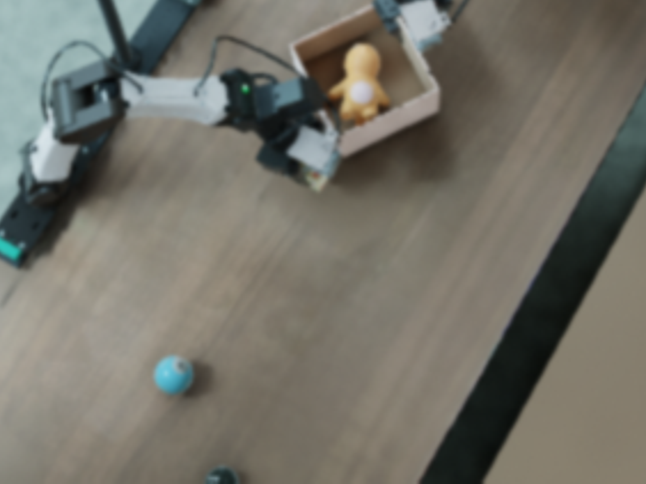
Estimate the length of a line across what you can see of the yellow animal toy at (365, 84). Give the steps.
Real size ≈ 11.8 cm
Edge pixels: (349, 119), (378, 57)
Size in the image = sqrt((378 - 349)^2 + (119 - 57)^2) = 68 px
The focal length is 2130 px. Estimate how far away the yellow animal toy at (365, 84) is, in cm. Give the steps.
Depth = focal length * real size / size in the image = 2130 * 11.8 / 68 = 369.6 cm
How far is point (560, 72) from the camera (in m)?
3.585
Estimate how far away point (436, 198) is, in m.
3.498
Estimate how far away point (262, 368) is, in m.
3.387
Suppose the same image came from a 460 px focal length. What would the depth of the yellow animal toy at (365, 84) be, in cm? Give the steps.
Depth = focal length * real size / size in the image = 460 * 11.8 / 68 = 79.8 cm
